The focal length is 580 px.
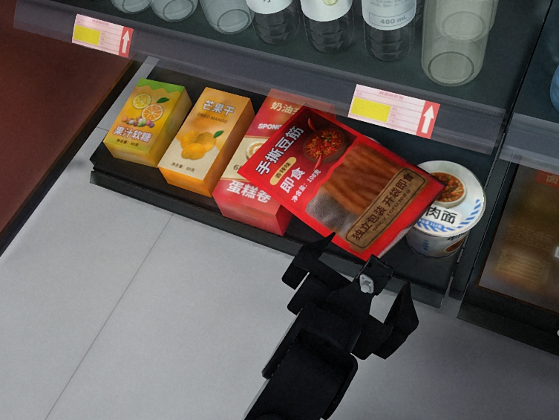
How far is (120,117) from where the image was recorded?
3.531ft

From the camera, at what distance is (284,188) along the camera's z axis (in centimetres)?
84.8

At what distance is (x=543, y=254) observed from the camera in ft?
2.766

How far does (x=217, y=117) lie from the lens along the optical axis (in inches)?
40.53

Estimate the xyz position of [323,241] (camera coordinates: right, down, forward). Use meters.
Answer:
(0.049, 0.035, 0.647)

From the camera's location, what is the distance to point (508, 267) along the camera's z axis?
2.768 ft

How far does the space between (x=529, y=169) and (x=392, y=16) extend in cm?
44.5

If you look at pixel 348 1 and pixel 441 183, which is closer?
pixel 348 1

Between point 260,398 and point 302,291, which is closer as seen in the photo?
point 260,398

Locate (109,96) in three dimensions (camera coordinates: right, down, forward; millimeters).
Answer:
(-368, -246, 1262)

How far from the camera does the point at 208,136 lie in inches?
39.81

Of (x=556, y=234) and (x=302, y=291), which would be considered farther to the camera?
(x=556, y=234)

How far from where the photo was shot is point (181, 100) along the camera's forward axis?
3.575ft

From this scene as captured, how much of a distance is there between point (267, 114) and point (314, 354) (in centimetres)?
53.6

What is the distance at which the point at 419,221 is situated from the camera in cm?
80.2

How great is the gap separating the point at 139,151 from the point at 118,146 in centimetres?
4.7

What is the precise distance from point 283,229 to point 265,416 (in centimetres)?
46.1
